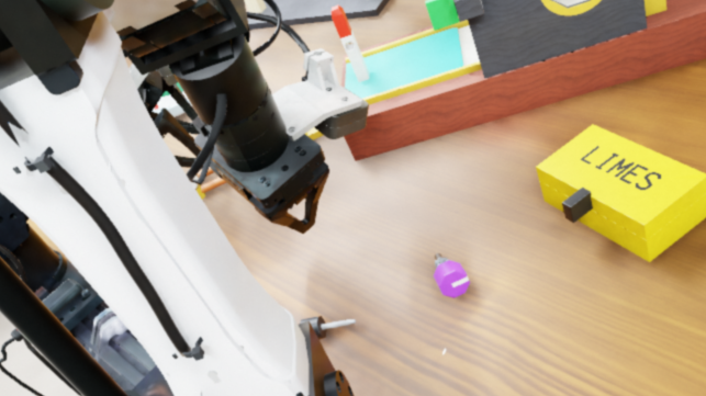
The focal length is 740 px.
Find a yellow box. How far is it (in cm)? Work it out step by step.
Position in the image: (647, 196)
Edges: (552, 153), (694, 226)
Span in the image = sqrt((694 - 552)**2 + (226 - 153)**2) = 160 px
Actual span ~ 12.5 cm
Depth = focal length * actual span / span in the image = 740 * 12.5 / 160 = 57.8 cm
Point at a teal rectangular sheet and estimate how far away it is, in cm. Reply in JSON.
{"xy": [427, 64], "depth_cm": 76.6}
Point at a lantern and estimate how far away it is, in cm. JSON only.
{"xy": [651, 2], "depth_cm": 67.7}
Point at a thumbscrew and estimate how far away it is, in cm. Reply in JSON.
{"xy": [451, 287], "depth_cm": 59.7}
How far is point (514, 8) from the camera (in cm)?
66.5
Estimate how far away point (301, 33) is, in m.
1.058
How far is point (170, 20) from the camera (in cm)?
45.8
